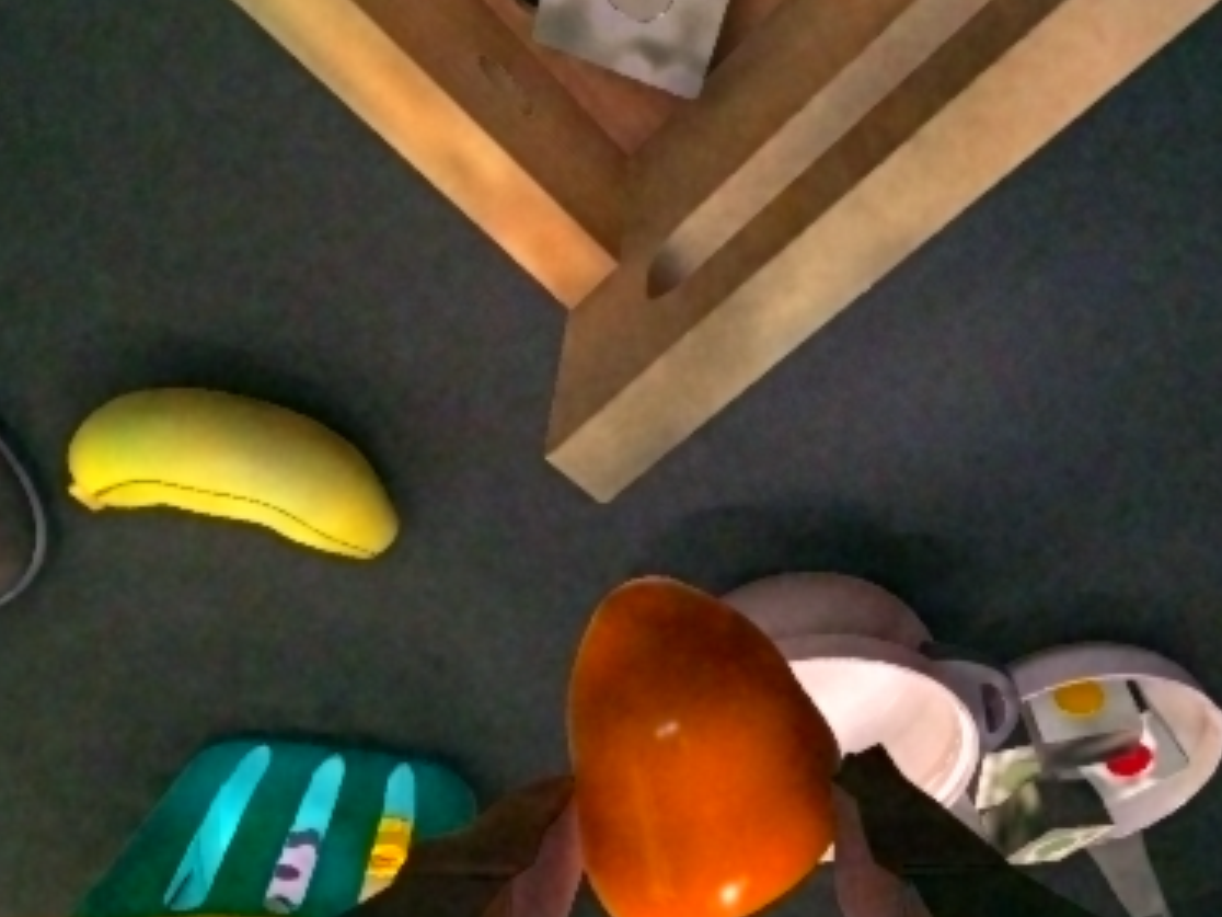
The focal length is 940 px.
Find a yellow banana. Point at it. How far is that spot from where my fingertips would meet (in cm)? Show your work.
Where the fingertips would meet: at (704, 789), depth ≈ 12.2 cm
Yellow banana: at (215, 435), depth ≈ 26.2 cm
Ahead = object depth − fingertip depth = 26.2 − 12.2 = 14.0 cm
Right of the fingertips ≈ -13.9 cm
Down from the fingertips ≈ -6.9 cm
Straight-line distance = √(ahead² + right² + down²) = √(14.0² + (-13.9)² + (-6.9)²) = 20.9 cm
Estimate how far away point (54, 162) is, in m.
0.240
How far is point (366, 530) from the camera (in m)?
0.288
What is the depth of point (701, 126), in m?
0.202
